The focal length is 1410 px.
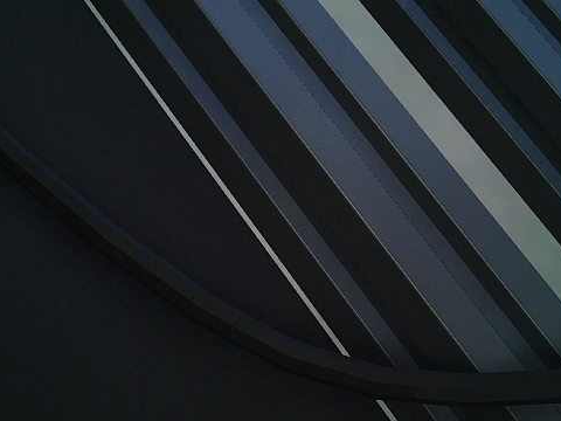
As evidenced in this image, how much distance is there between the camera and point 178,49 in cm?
31.9

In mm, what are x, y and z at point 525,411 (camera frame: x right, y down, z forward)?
(46, 38, 265)

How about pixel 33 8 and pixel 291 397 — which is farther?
pixel 33 8

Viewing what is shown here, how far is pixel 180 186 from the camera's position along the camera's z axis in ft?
0.99

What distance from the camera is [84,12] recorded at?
32.2cm

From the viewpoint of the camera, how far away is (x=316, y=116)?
0.962ft

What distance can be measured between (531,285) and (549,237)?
1101mm

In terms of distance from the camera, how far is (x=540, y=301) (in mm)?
284

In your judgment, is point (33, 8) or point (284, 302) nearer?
point (284, 302)

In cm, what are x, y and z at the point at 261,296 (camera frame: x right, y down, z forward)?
(-0.4, 1.8, 29.1)

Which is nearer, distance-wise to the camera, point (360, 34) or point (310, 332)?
point (310, 332)

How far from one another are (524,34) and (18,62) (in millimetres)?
119

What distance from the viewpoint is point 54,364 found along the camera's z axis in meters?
0.26

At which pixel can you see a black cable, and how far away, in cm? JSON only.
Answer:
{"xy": [12, 159], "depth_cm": 28.1}

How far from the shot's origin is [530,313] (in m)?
0.28

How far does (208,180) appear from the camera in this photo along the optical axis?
0.30 meters

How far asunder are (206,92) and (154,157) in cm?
2.1

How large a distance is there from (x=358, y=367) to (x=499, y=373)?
26 mm
